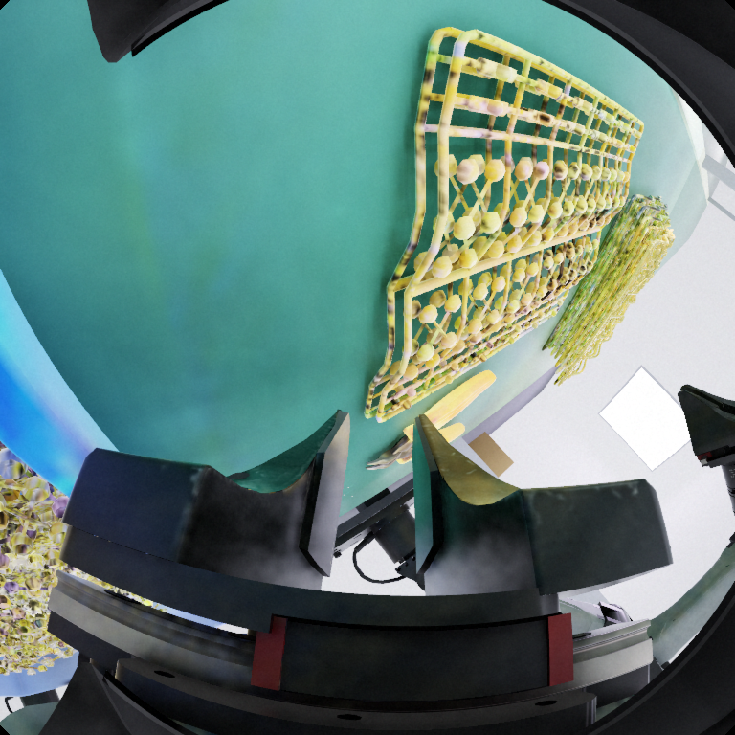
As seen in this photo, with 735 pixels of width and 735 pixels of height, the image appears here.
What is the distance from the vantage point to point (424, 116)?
0.086 meters

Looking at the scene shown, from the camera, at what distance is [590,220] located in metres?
0.199

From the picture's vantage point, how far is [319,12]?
5.2cm

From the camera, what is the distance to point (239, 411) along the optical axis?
0.462 ft

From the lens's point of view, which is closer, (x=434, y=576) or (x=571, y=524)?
(x=571, y=524)

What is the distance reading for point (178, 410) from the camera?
0.385 feet

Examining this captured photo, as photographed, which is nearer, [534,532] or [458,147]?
[534,532]

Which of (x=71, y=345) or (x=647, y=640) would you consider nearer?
(x=647, y=640)

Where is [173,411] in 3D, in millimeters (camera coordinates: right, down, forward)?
(-71, 16, 116)

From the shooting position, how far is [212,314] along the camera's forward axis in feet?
0.330

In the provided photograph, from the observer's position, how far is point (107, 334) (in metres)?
0.080

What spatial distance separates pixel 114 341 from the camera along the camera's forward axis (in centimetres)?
8.3

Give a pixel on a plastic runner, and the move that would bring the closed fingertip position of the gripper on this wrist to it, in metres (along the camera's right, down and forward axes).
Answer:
(471, 167), offset (0.028, -0.081, -0.047)

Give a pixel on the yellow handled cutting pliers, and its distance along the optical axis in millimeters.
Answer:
(480, 381), 294 millimeters

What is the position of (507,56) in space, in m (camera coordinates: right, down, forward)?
(0.049, -0.108, 0.082)

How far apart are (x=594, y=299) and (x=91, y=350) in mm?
428

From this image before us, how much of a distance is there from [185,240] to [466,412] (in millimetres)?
359

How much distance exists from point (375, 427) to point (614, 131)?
0.887 feet

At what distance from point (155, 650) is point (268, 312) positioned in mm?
103
